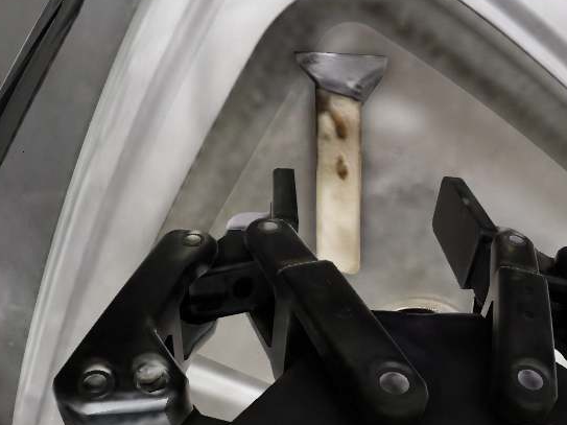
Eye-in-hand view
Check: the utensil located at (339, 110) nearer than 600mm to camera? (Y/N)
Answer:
Y
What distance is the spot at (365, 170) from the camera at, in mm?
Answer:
326mm
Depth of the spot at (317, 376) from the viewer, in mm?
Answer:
81mm
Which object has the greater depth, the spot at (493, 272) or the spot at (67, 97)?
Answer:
The spot at (67, 97)
